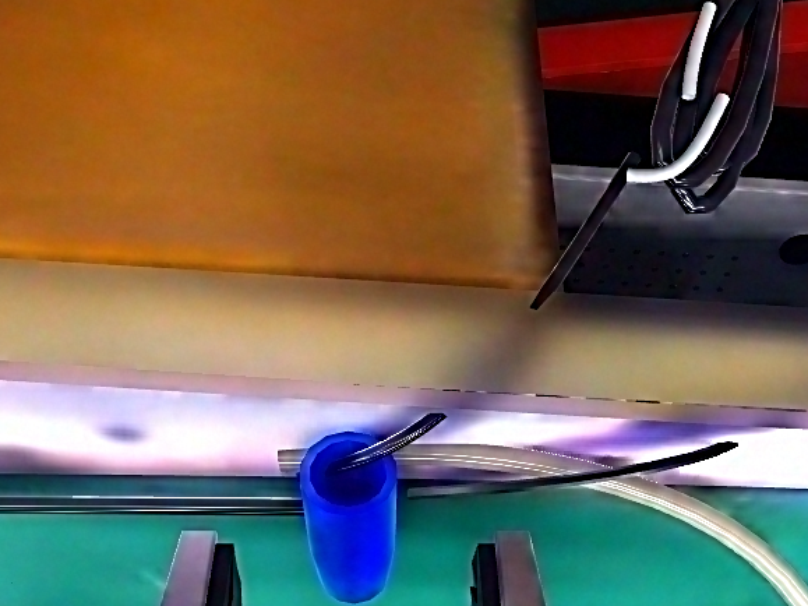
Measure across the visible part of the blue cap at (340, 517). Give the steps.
True span ≈ 1.1 cm
Endpoints: (304, 517), (396, 517)
Span in the image = 396 - 304 = 92 px
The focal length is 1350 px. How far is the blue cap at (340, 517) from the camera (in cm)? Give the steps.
Depth = focal length * true span / span in the image = 1350 * 1.1 / 92 = 16.1 cm
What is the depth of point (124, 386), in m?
0.149
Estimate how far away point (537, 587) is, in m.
0.146
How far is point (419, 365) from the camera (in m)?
0.154
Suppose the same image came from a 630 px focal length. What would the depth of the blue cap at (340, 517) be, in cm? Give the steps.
Depth = focal length * true span / span in the image = 630 * 1.1 / 92 = 7.5 cm
